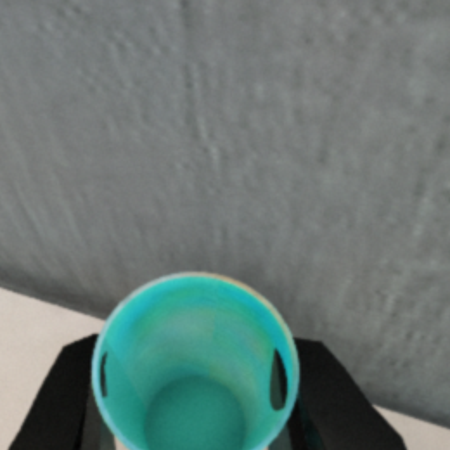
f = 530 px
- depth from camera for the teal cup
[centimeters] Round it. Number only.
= 14
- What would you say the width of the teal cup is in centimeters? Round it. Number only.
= 4
